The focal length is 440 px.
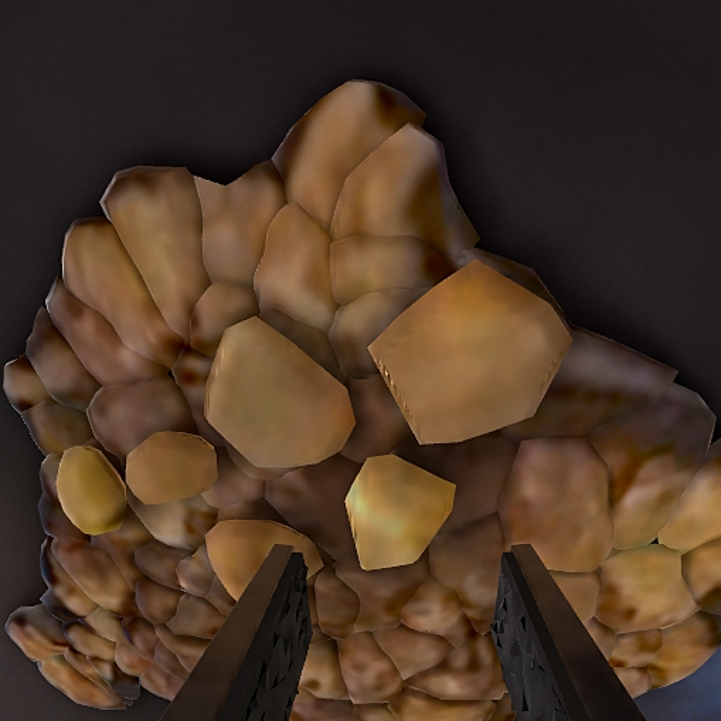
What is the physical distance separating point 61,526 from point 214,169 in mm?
150

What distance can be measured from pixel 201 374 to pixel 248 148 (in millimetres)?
67

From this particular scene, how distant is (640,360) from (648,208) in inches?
1.53

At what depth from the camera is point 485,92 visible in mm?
80

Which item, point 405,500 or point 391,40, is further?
point 405,500

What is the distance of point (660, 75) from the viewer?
0.062m

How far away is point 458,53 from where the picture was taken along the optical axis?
7.5 centimetres

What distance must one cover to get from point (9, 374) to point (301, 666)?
0.434ft

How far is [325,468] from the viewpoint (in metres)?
0.129

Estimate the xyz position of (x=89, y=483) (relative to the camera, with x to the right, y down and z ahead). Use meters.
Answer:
(-0.087, 0.040, 0.118)

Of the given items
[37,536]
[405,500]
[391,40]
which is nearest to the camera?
[391,40]

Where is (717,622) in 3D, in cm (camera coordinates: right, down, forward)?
(12.8, 10.1, 10.2)

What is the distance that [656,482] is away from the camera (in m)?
0.104

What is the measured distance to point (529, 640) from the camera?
0.053 m

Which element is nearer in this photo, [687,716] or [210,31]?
[210,31]

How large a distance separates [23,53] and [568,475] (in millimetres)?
190

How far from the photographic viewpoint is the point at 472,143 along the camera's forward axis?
90 millimetres

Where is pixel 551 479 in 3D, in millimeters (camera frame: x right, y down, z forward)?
(54, 35, 114)

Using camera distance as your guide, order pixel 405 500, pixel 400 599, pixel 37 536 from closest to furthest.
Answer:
pixel 405 500
pixel 400 599
pixel 37 536

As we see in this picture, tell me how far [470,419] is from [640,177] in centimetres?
7.1

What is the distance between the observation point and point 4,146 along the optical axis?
0.281 feet

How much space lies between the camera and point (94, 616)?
150 millimetres

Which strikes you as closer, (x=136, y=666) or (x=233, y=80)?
(x=233, y=80)
